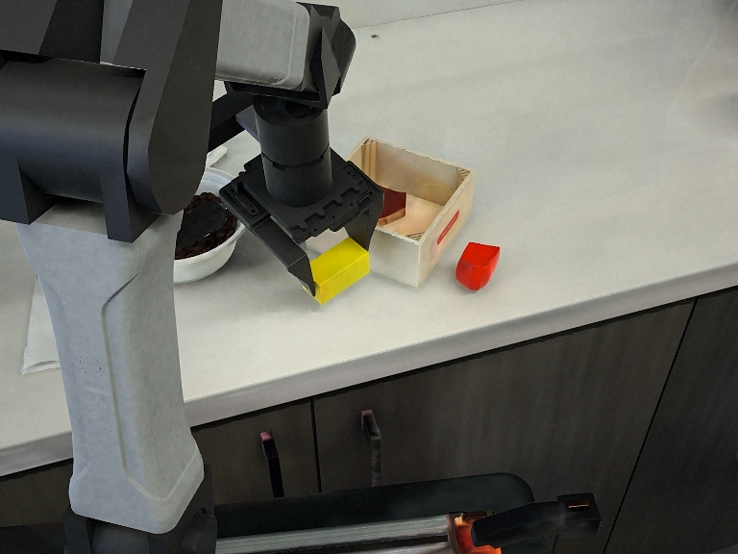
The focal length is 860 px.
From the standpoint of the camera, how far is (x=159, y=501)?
0.476m

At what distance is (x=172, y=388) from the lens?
0.476 m

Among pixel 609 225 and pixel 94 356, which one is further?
pixel 609 225

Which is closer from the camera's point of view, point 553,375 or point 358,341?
point 358,341

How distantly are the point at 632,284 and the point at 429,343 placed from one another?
0.723 ft

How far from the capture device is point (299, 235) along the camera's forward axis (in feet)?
2.379

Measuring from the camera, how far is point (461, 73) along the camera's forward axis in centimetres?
115.1

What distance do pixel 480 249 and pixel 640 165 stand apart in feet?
0.918

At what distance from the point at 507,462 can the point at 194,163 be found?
0.742 m

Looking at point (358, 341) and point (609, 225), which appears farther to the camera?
point (609, 225)

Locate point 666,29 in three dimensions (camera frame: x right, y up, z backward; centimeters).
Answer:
(42.7, 35.5, -123.1)

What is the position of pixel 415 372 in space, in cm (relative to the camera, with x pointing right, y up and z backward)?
(4.7, -9.6, -86.2)

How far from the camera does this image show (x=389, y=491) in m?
0.733

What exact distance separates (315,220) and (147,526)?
12.66 inches

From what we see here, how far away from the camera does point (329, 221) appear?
0.732 m

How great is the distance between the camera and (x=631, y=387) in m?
1.013

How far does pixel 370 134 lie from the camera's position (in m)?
1.053

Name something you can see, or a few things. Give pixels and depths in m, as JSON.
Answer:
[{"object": "white bowl", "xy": [206, 265], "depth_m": 0.845}, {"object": "red faceted block", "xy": [474, 272], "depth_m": 0.829}]
